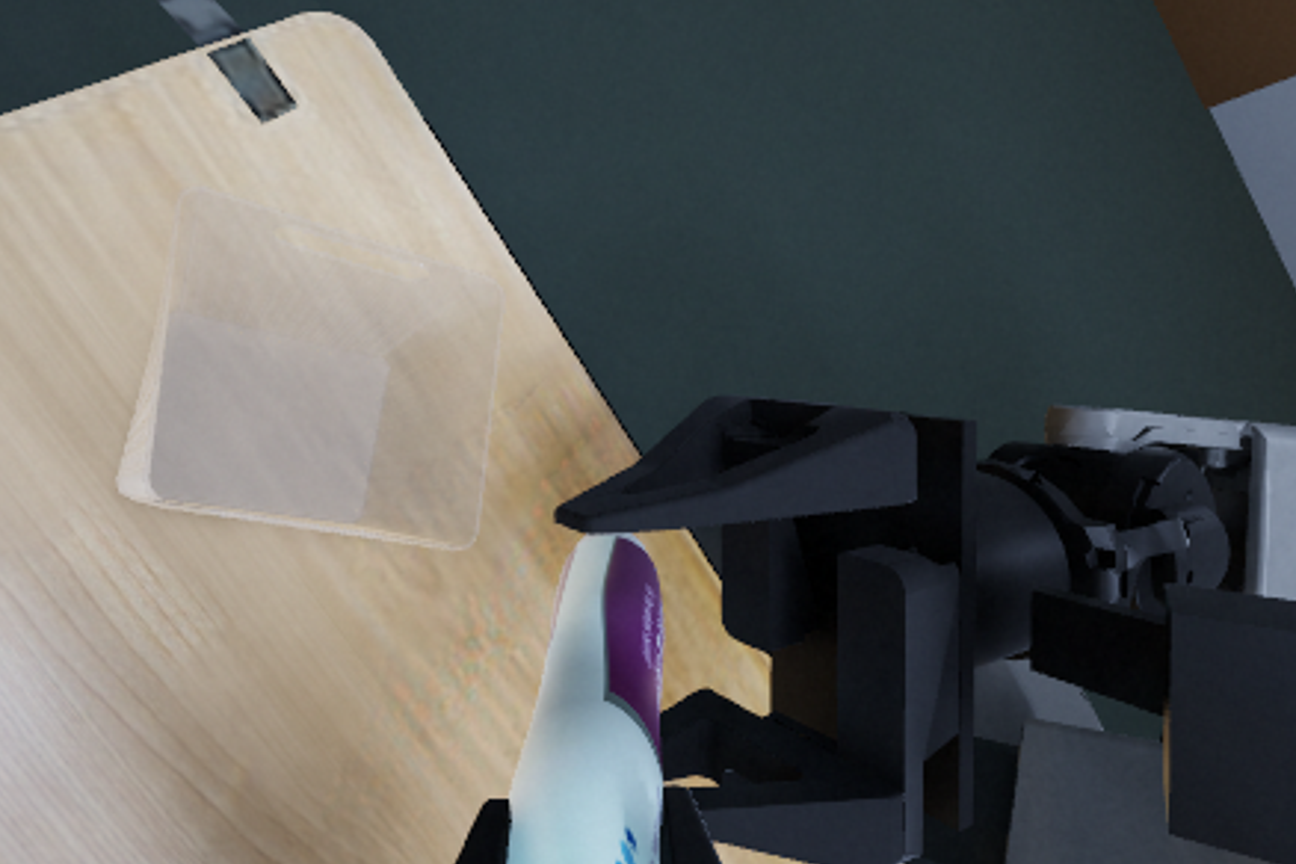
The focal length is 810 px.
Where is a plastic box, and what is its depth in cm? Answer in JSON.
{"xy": [380, 427], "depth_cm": 37.2}
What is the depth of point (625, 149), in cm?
129.2
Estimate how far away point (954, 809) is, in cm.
20.3
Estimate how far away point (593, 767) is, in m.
0.108
